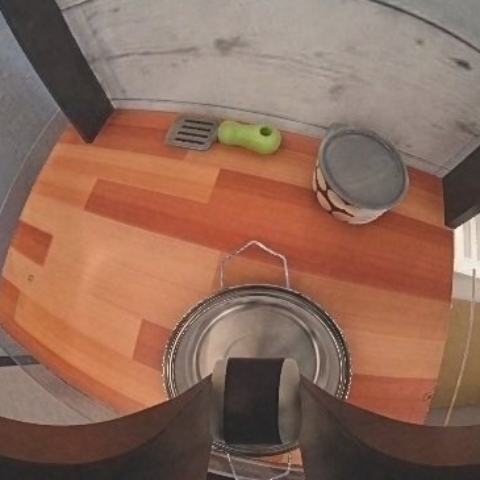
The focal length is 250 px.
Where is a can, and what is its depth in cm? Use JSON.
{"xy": [328, 201], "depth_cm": 15.8}
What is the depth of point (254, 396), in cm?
7.4
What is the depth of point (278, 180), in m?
0.177
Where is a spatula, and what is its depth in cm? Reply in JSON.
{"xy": [209, 132], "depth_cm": 18.7}
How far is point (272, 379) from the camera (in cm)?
8.0
